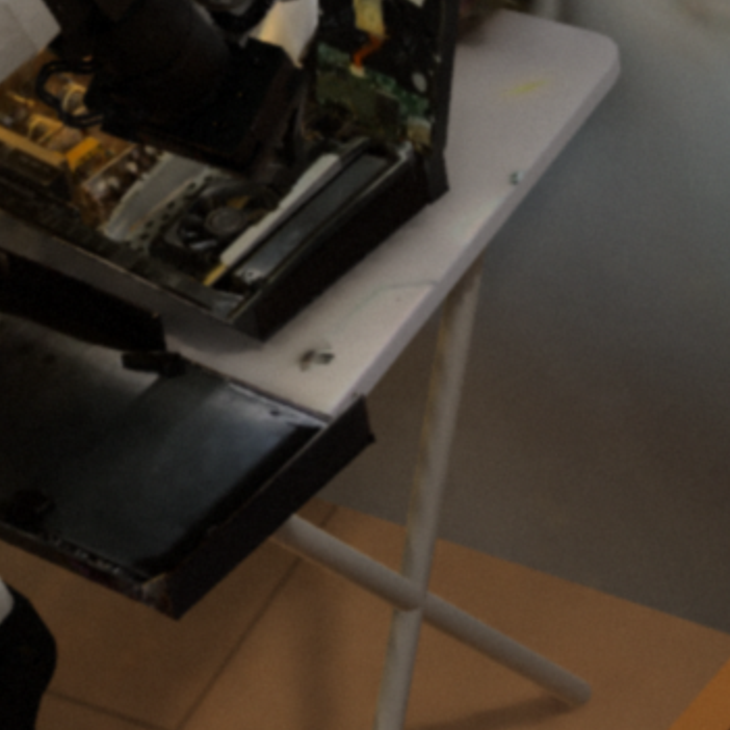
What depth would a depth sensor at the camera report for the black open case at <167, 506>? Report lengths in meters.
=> 2.31 meters.
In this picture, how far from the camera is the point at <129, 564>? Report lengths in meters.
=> 2.28 meters.
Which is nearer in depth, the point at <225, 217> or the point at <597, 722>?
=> The point at <225, 217>.
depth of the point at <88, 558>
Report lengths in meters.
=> 2.28 meters.
